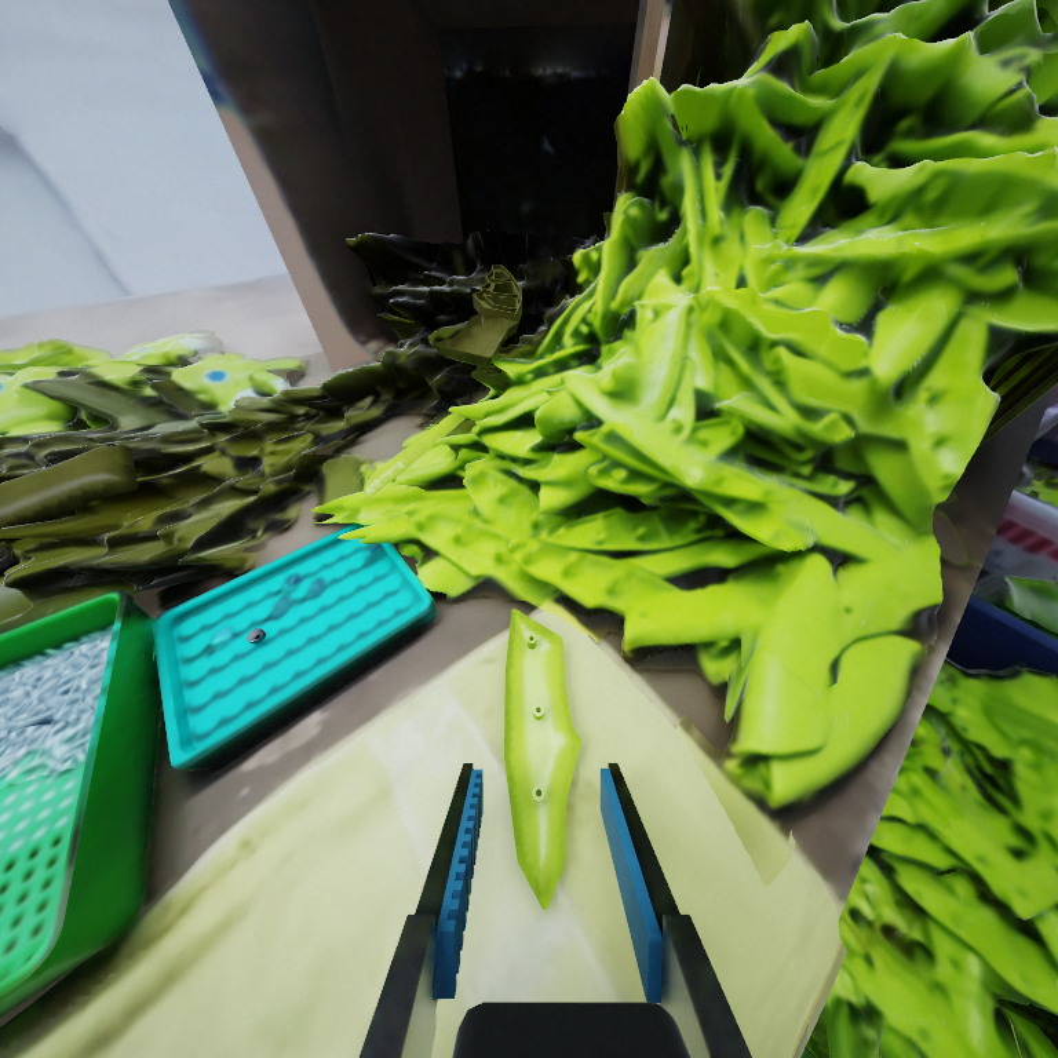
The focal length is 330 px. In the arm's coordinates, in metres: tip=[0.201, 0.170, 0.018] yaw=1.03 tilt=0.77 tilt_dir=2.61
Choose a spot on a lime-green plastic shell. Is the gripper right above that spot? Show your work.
Lime-green plastic shell: at (540, 858)
Spot straight below the gripper: (539, 793)
Offset right in the picture ≈ 0.000 m
Offset up in the picture ≈ -0.020 m
Picture right, in the arm's axes = (cos(yaw), sin(yaw)) = (cos(1.03), sin(1.03)) = (0.515, 0.857)
Picture up, in the arm's axes = (-sin(yaw), cos(yaw)) = (-0.857, 0.515)
Move = offset right × picture right + offset up × picture up = 0.000 × (0.515, 0.857) + (-0.020) × (-0.857, 0.515) = (0.017, -0.010) m
New position = tip + move = (0.201, 0.170) + (0.017, -0.010) = (0.218, 0.160) m
Length of the move = √(0.017² + (-0.010)²) = 0.01972 m
Lined up (within 0.02 m)? 0.01972 < 0.02, so yes
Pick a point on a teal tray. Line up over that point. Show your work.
Teal tray: at (221, 703)
Spot straight below the gripper: (539, 793)
Offset right in the picture ≈ -0.160 m
Offset up in the picture ≈ 0.035 m
Picture right, in the arm's axes = (cos(yaw), sin(yaw)) = (cos(1.03), sin(1.03)) = (0.515, 0.857)
Picture up, in the arm's axes = (-sin(yaw), cos(yaw)) = (-0.857, 0.515)
Move = offset right × picture right + offset up × picture up = -0.160 × (0.515, 0.857) + 0.035 × (-0.857, 0.515) = (-0.112, -0.119) m
New position = tip + move = (0.201, 0.170) + (-0.112, -0.119) = (0.089, 0.051) m
Length of the move = √((-0.112)² + (-0.119)²) = 0.163 m
Lined up before the move (within 0.02 m)? 0.163 ≥ 0.02, so no
